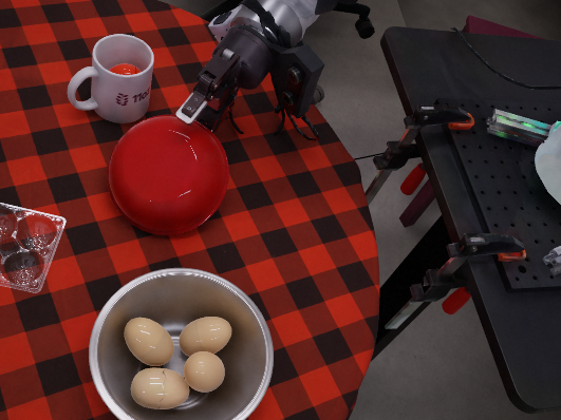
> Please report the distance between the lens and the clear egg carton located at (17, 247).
Approximately 78.0 centimeters.
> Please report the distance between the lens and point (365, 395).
Approximately 161.3 centimeters.
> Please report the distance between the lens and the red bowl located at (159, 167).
Approximately 81.8 centimeters.
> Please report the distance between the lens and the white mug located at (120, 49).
Approximately 93.2 centimeters.
